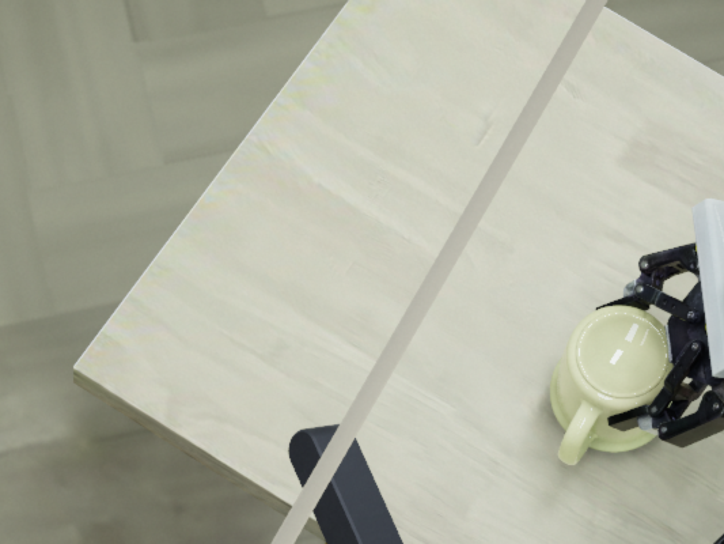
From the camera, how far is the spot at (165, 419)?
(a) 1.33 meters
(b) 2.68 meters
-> (b)
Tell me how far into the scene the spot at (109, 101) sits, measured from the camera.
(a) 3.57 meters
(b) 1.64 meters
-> (a)
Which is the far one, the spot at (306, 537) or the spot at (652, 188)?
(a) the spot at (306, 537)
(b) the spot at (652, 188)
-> (a)
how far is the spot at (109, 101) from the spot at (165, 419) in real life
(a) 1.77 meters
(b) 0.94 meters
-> (b)
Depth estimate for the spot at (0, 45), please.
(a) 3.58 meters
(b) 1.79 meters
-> (a)
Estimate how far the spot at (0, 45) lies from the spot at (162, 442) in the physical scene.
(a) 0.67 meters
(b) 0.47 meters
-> (b)
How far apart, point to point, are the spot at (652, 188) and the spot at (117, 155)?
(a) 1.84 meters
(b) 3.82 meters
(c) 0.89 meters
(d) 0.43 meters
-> (c)
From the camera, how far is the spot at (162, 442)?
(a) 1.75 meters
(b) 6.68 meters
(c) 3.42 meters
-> (c)
